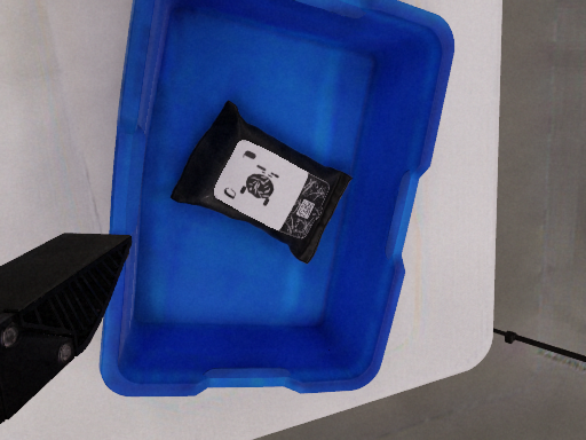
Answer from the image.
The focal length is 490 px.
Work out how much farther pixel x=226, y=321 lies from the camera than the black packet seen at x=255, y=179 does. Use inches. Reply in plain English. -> The front-to-back separation from the black packet seen at x=255, y=179 back to pixel x=226, y=321 is 2.4 inches.
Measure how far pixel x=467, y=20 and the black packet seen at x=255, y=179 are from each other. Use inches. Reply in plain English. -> The estimated distance from the black packet seen at x=255, y=179 to pixel x=467, y=20 is 10.4 inches.
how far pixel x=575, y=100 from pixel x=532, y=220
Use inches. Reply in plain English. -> Pixel x=575, y=100 and pixel x=532, y=220 are 15.2 inches apart.
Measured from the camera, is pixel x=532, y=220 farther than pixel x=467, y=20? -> yes
